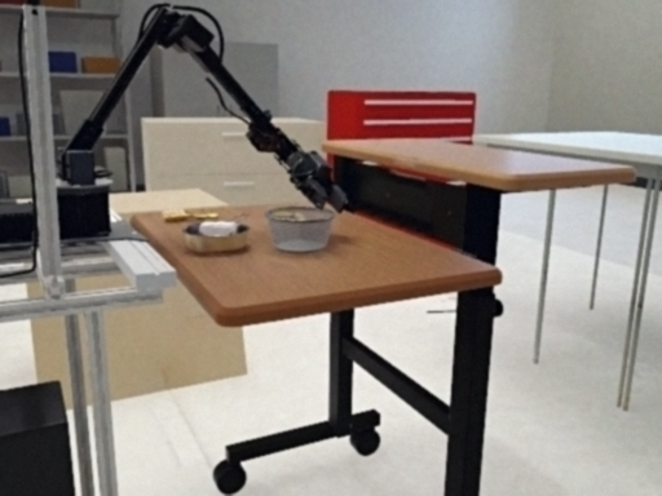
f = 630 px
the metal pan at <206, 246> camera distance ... 0.937 m.
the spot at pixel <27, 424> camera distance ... 0.763 m.
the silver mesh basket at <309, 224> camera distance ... 0.928 m.
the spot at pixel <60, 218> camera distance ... 0.891 m.
